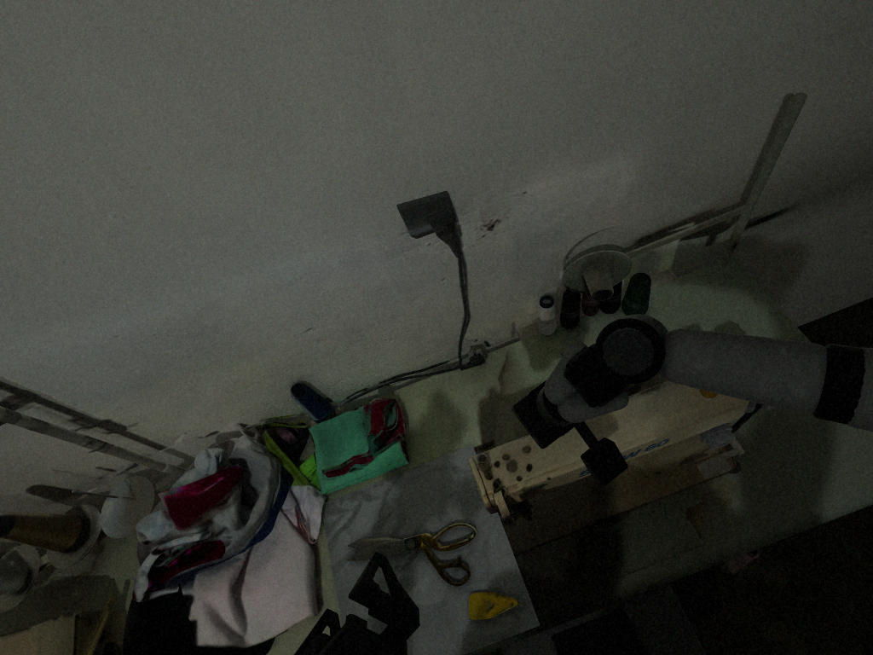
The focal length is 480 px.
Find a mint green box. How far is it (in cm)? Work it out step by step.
Position in the image: (339, 467)
Edges: (343, 412), (368, 479)
Size in the image = √((368 - 343)² + (479 - 412)²) = 72 px
Actual size ≈ 14.8 cm
Depth = focal length · actual size / size in the image = 480 · 14.8 / 72 = 98.7 cm
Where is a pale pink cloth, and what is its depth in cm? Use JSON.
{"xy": [213, 599], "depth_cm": 85.7}
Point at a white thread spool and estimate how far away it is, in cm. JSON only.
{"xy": [543, 318], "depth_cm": 101.1}
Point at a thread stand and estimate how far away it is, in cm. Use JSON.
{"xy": [621, 263], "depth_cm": 89.3}
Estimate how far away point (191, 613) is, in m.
0.843
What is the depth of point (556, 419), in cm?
57.2
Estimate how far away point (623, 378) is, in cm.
46.7
